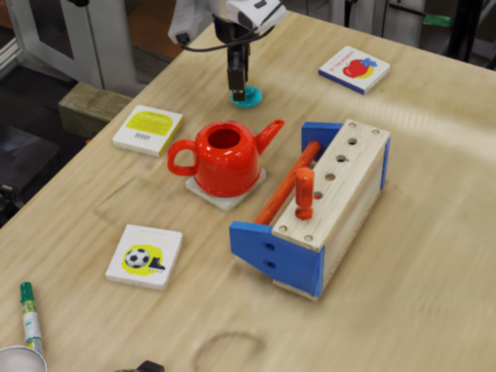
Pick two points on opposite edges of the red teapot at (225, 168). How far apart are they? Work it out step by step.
Actual size ≈ 12.2 cm
Opposite edges: (225, 120), (226, 198)
Size in the image = sqrt((226 - 225)^2 + (198 - 120)^2) = 78 px
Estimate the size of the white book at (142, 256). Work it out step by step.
Actual size ≈ 9.2 cm
Opposite edges: (115, 251), (175, 262)
Size in the image = sqrt((175 - 115)^2 + (262 - 251)^2) = 61 px
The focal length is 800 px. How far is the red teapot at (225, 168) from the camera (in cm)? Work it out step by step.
Depth = focal length * actual size / size in the image = 800 * 12.2 / 78 = 125.1 cm
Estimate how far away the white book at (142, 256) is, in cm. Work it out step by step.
Depth = focal length * actual size / size in the image = 800 * 9.2 / 61 = 120.7 cm
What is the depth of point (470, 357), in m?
1.05
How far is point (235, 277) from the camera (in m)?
1.16
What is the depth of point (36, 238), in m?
1.22
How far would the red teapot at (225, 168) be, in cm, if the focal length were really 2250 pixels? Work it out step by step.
Depth = focal length * actual size / size in the image = 2250 * 12.2 / 78 = 351.9 cm
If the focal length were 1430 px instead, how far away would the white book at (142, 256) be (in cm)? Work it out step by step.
Depth = focal length * actual size / size in the image = 1430 * 9.2 / 61 = 215.7 cm
